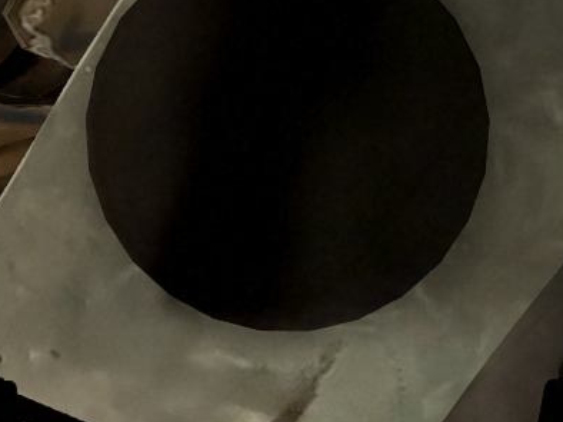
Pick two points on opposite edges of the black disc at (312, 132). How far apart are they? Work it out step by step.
True size: about 8.9 cm
Opposite edges: (86, 122), (488, 140)
Size in the image = sqrt((488 - 86)^2 + (140 - 122)^2) = 402 px
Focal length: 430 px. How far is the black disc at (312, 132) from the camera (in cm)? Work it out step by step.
Distance from the camera = focal length * true size / size in the image = 430 * 8.9 / 402 = 9.5 cm
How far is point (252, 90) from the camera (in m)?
0.09
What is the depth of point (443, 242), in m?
0.10
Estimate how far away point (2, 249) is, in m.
0.11
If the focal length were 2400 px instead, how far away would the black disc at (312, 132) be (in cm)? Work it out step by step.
Distance from the camera = focal length * true size / size in the image = 2400 * 8.9 / 402 = 53.1 cm
